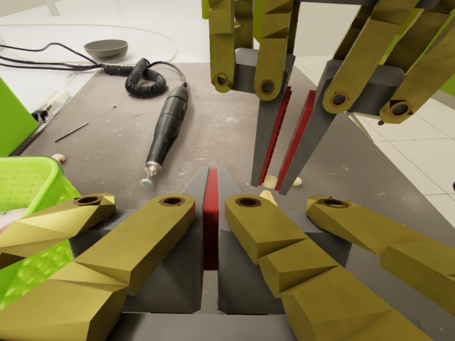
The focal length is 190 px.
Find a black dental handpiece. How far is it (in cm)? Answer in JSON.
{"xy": [178, 109], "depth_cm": 22.5}
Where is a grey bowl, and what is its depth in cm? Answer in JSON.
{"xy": [101, 52], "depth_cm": 38.3}
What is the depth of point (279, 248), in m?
0.03
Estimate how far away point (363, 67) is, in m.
0.06
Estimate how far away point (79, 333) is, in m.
0.02
